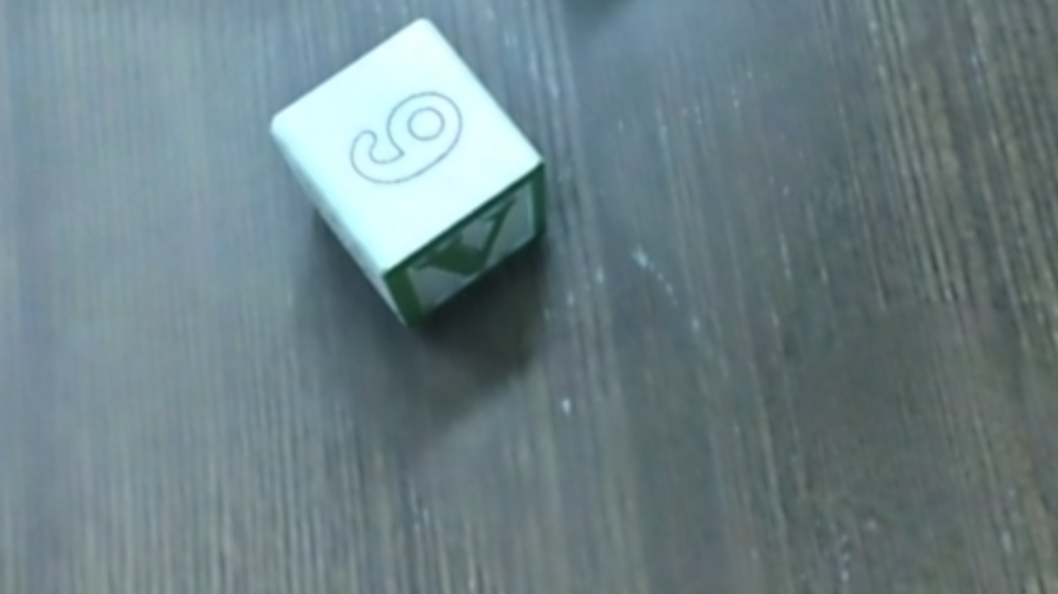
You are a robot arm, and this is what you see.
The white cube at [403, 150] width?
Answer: 0.032 meters
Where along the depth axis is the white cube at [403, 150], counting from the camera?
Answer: 0.157 meters
